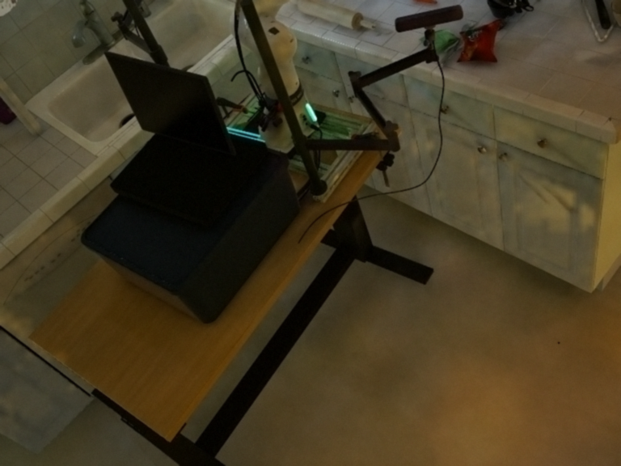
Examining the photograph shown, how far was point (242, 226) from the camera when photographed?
1679 mm

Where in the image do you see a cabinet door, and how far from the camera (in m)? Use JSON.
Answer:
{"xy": [473, 202], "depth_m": 2.343}

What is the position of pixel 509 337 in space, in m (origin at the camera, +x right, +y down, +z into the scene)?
(0.726, 0.383, 2.345)

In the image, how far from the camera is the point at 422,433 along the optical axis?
7.290 feet

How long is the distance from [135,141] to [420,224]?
1.248 m

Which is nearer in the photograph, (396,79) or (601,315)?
(396,79)

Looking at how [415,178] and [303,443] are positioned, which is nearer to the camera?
[303,443]

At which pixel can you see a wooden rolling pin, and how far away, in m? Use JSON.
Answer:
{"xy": [331, 14], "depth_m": 2.210}

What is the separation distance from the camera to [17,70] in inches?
95.76

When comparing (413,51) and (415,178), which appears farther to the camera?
(415,178)

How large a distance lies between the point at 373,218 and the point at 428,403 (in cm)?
90.0

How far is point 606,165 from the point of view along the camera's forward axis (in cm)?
176.7

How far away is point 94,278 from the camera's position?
1.950 m

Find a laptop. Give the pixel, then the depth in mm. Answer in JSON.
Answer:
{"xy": [204, 178], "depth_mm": 1725}

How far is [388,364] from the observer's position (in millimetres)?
2414

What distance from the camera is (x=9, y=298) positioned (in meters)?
2.094

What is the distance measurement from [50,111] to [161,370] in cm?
128.0

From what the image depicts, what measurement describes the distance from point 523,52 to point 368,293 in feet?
3.748

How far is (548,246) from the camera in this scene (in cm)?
221.4

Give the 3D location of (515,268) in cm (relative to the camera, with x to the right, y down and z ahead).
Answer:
(80.3, 13.8, 251.2)

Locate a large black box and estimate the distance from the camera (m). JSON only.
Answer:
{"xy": [172, 269], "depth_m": 1.616}
